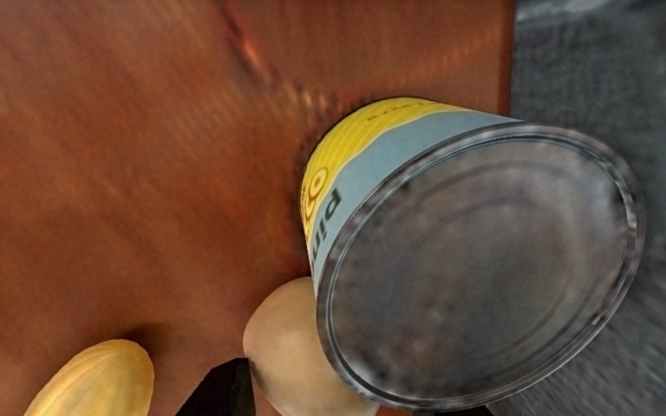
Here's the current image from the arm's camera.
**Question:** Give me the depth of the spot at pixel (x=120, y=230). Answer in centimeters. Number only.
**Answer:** 9.9

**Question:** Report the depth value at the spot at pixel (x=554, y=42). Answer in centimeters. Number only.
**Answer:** 8.6

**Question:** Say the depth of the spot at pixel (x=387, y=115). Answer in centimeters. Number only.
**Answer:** 7.6

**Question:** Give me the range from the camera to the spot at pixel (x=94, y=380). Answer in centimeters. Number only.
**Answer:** 9.1

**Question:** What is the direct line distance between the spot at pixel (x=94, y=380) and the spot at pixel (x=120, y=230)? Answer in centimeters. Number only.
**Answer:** 4.3

